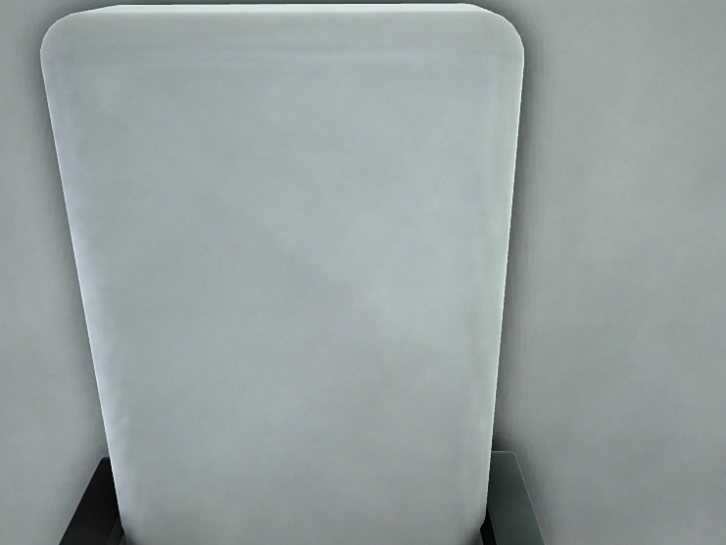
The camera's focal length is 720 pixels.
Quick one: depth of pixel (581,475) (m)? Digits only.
0.099
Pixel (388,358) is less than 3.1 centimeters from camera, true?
No
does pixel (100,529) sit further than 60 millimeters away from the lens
Yes
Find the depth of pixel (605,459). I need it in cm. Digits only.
9.7
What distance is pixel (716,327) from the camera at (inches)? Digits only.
3.5
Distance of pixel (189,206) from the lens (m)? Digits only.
0.064
